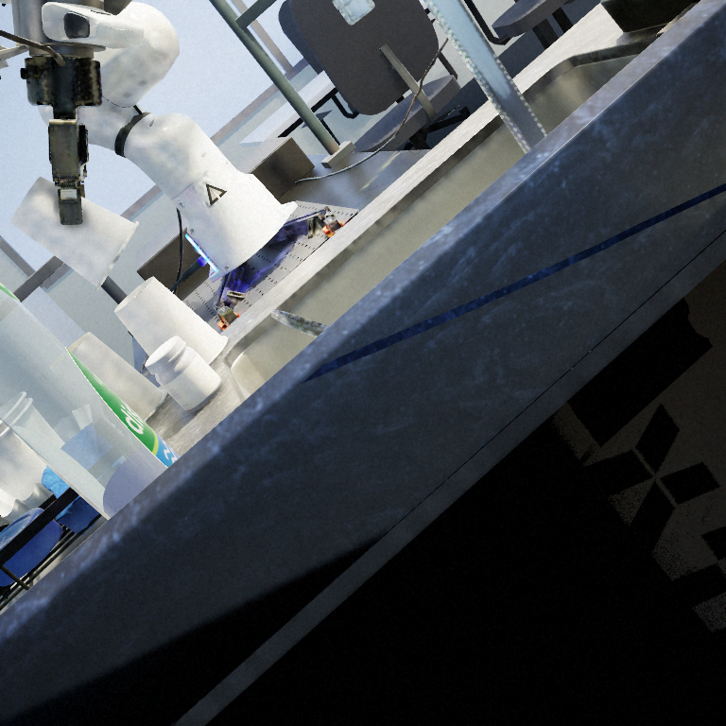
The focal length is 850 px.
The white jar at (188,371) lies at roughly 83.5 cm from the camera.
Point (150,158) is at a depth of 127.2 cm.
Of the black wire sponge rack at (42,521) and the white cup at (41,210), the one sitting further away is the white cup.
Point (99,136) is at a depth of 126.8 cm.
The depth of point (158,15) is 120.4 cm.
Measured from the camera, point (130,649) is 42.8 cm away.
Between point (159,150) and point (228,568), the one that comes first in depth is point (228,568).
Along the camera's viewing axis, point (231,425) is 42.3 cm out.
